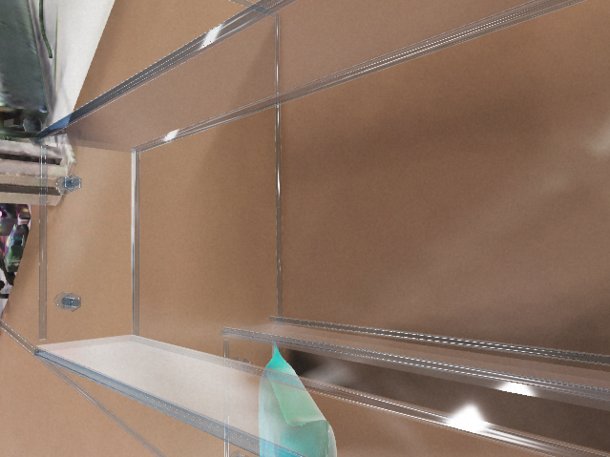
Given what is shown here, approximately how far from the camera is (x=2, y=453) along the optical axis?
0.604 m

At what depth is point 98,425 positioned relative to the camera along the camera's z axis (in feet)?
1.303

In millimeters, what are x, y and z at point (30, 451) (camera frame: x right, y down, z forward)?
(-283, 230, 525)

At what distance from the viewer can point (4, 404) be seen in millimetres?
602

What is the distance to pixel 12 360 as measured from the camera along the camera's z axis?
579 millimetres

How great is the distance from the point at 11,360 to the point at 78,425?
0.212 meters

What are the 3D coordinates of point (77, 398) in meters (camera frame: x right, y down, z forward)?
(-0.191, 0.143, 0.431)

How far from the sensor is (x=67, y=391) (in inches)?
17.69

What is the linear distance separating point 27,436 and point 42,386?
0.078m

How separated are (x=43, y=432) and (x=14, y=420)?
0.338ft

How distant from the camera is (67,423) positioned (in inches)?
17.62

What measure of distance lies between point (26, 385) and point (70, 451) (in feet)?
0.449

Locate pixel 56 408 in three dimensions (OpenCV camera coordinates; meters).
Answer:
(-0.227, 0.165, 0.468)

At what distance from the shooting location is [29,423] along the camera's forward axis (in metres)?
0.529

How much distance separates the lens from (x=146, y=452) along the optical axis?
0.339 metres

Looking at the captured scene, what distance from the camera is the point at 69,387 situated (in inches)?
17.56
